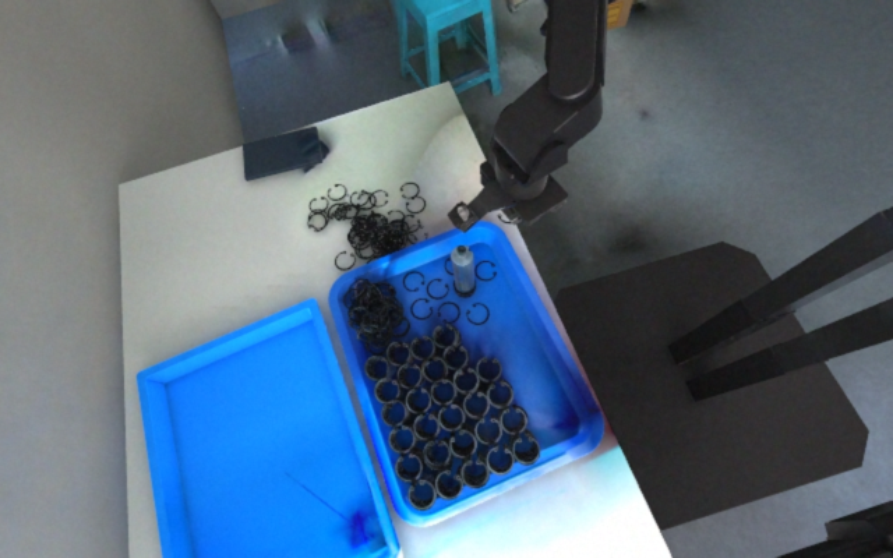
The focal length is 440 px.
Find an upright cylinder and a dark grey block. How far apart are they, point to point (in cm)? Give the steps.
Upright cylinder: pixel (465, 265), depth ≈ 60.5 cm
Dark grey block: pixel (267, 161), depth ≈ 84.6 cm
Gap in the image plane ≈ 42.6 cm
Depth gap = 84.6 - 60.5 = 24.1 cm
Distance = sqrt(gap in the image plane^2 + depth gap^2) = sqrt(42.6^2 + 24.1^2) = 48.9 cm
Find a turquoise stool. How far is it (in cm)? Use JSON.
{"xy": [448, 10], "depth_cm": 145.9}
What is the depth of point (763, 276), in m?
1.183
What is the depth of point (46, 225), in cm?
66.8
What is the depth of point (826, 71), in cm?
175.4
